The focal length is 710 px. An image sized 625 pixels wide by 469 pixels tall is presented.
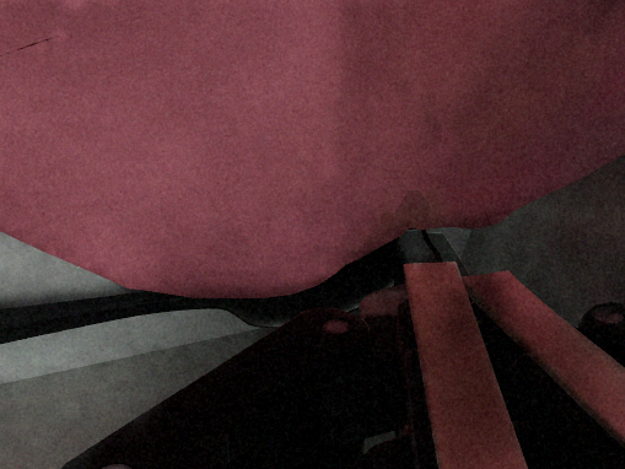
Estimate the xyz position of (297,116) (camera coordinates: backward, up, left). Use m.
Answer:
(-0.090, 0.015, 0.002)

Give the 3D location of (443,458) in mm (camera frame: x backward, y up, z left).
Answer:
(-78, -25, -14)

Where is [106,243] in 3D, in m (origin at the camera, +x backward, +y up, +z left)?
(-0.093, -0.001, 0.027)

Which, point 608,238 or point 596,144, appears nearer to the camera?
point 596,144

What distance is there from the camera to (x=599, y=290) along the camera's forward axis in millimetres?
155

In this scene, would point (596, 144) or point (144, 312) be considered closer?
point (596, 144)

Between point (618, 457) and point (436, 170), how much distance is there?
0.157 ft

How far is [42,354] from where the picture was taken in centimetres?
15.1

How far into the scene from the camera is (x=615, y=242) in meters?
0.150

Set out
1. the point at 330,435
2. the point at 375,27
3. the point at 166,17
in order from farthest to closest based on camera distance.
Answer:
1. the point at 330,435
2. the point at 375,27
3. the point at 166,17

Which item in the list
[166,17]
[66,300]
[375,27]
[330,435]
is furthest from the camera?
[66,300]

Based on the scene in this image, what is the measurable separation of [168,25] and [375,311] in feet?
0.260

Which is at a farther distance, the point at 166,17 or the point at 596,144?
the point at 596,144

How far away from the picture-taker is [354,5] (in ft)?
0.286

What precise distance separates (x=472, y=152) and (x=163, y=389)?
0.089 metres

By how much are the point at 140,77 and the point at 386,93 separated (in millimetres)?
37

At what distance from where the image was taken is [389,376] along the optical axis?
0.400 feet

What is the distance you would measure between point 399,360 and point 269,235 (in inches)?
1.39

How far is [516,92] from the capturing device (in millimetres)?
104

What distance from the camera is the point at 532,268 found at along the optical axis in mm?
172

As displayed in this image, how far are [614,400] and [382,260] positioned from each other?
83 millimetres

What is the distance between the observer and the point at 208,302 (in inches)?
6.17

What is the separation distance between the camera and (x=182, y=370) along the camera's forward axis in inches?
6.43
